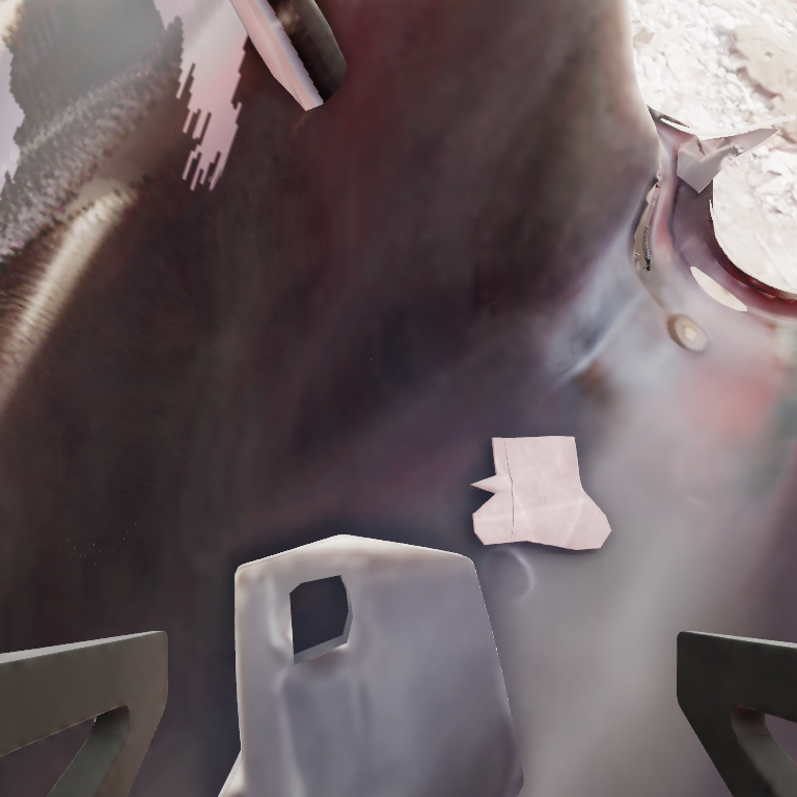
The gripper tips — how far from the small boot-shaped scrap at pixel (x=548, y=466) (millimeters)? 155 mm
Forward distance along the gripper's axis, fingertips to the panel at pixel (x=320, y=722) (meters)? 0.077 m
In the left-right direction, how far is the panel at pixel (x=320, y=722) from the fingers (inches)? Left 1.2 in
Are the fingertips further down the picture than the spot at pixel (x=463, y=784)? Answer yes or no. No
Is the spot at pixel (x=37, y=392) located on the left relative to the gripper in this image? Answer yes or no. Yes
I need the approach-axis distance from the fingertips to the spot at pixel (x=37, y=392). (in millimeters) 32 mm
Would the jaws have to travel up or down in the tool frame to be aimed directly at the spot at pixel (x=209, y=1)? Up
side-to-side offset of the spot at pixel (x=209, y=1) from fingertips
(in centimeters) Left 4.3 cm
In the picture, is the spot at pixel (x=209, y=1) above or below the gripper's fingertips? Above
